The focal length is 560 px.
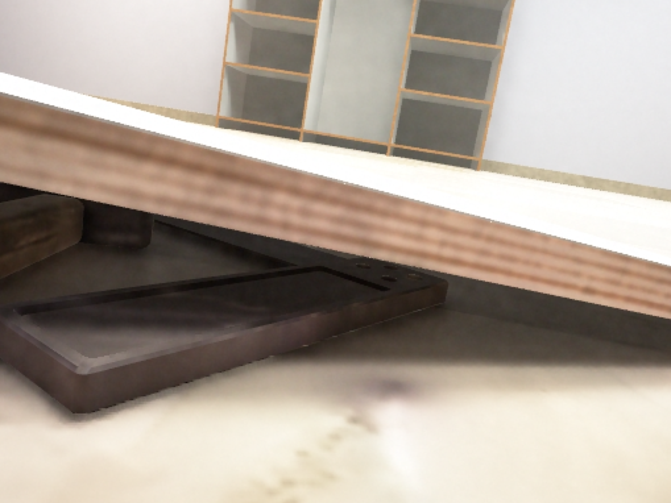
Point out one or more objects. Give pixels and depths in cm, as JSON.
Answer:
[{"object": "large white board", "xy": [373, 220], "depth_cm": 17.2}]

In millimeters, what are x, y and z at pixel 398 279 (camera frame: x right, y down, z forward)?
(30, 13, 265)

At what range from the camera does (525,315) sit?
0.288 m

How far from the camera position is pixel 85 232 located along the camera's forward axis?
0.283m

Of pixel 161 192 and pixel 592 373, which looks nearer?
pixel 161 192

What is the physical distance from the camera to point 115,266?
10.05 inches

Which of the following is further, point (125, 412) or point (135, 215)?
point (135, 215)

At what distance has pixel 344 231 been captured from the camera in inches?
6.68

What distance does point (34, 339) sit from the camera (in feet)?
0.458

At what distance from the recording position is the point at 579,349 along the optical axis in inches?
9.65

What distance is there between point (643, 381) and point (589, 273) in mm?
51

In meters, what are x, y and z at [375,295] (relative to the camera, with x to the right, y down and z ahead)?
(0.016, 0.018, 0.231)

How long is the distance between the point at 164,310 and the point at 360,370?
0.066m

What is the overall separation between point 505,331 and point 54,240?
0.205 metres

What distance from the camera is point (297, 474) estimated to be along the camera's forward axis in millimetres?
123

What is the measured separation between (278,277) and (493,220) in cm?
9.7

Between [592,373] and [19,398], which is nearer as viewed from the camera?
[19,398]

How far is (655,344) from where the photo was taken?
0.274 metres
